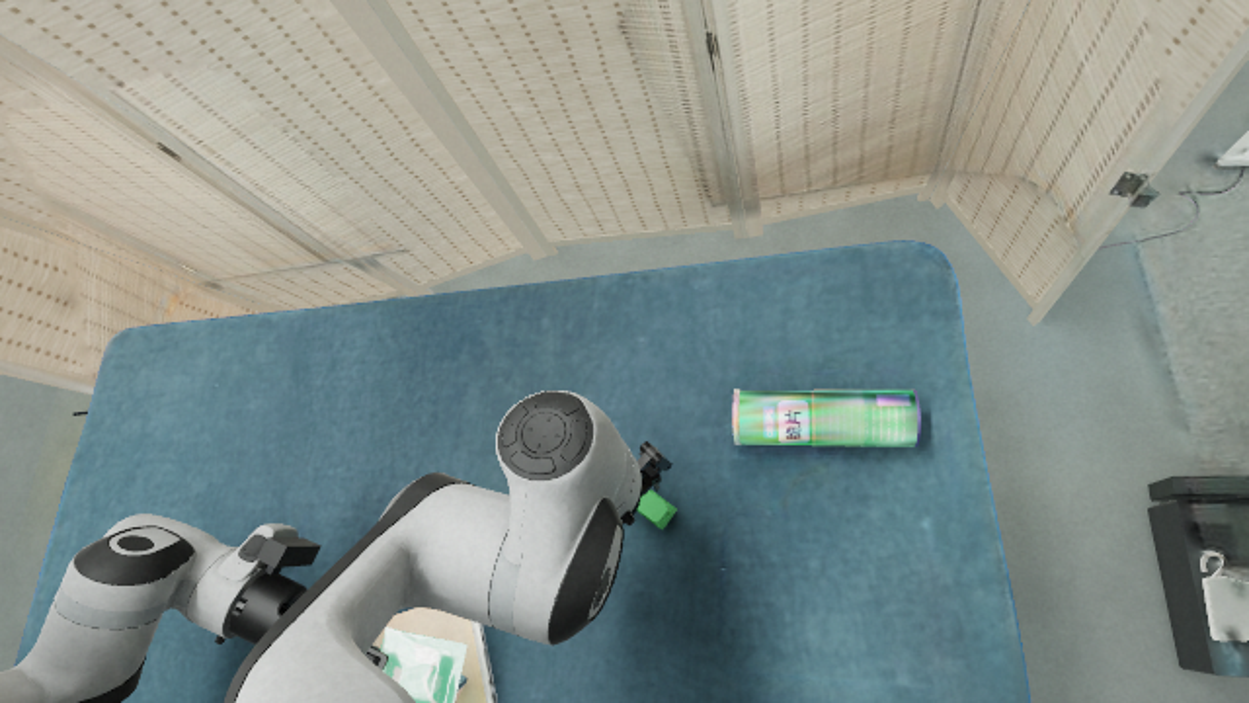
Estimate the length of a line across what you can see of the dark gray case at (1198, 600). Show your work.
Physical span ≈ 30.4 cm
Endpoints: (1198, 498), (1198, 671)
Apparent span = 671 - 498 = 173 px
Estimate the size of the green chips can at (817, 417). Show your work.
Physical span ≈ 20.1 cm
Endpoints: (740, 417), (920, 417)
Apparent span = 920 - 740 = 180 px
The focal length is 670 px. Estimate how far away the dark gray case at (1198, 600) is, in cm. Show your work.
Depth = focal length · physical span / apparent span = 670 · 30.4 / 173 = 117.7 cm
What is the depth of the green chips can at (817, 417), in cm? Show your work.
Depth = focal length · physical span / apparent span = 670 · 20.1 / 180 = 74.8 cm
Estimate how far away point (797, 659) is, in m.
0.763
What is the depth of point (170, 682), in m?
0.946
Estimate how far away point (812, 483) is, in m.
0.824
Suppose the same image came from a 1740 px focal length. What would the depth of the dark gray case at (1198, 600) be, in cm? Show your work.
Depth = focal length · physical span / apparent span = 1740 · 30.4 / 173 = 305.8 cm
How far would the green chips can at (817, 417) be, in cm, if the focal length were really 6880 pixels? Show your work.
Depth = focal length · physical span / apparent span = 6880 · 20.1 / 180 = 768.3 cm
